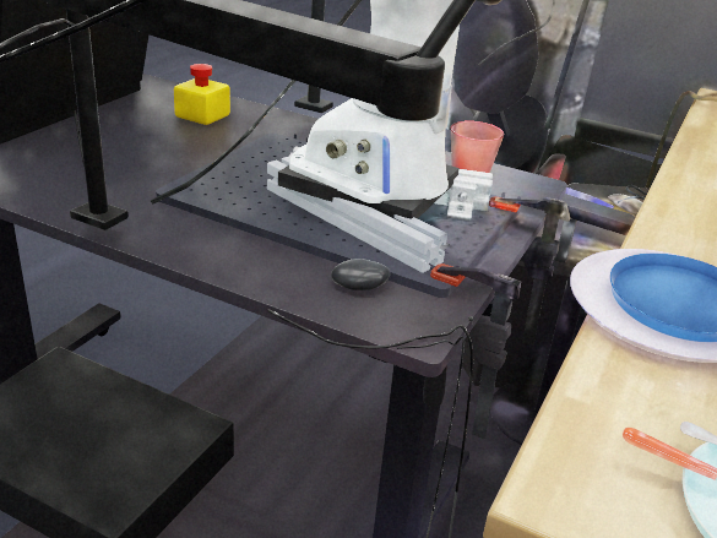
(1) Between the stop button at (211, 104) and the light purple plate at (599, 303), what's the distance?
Solution: Around 76.0 cm
(2) I want to know how far the stop button at (211, 104) is from the camera.
Solution: Around 135.2 cm
(3) From this vantage point, how far off is the light purple plate at (599, 303)?
Solution: Around 96.6 cm
(4) does point (114, 381) sit closer to the lens than point (370, 261) does
Answer yes or no.
Solution: No
